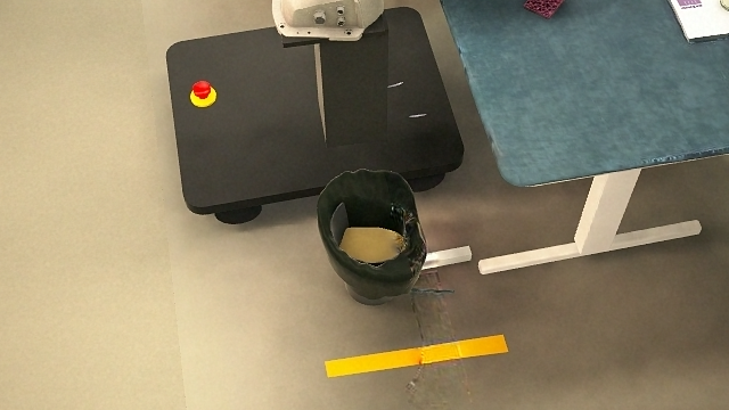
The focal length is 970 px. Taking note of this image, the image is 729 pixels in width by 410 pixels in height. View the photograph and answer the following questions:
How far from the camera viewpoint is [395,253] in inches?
86.16

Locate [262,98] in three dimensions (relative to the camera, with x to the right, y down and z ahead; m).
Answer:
(-0.269, -0.281, 2.546)

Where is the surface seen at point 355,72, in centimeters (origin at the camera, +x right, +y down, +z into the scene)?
(-1.8, -27.6, 201.0)

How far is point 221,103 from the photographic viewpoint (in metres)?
2.54

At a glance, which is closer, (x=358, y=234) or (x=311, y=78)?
(x=358, y=234)

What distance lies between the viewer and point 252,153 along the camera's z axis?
96.35 inches

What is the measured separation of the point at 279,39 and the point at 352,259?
2.701 feet

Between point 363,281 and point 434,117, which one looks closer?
point 363,281

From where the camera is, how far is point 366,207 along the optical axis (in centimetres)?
223.3

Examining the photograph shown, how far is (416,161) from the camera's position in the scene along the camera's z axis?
2.43 metres

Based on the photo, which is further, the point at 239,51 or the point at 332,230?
the point at 239,51

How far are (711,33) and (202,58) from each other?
134.1cm

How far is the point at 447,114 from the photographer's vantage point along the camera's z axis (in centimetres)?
251.1

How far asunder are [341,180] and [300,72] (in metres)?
0.49

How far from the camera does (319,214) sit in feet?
7.11

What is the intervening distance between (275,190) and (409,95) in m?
0.46

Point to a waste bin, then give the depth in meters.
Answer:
[391,254], 2.185 meters

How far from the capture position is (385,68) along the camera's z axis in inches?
79.36
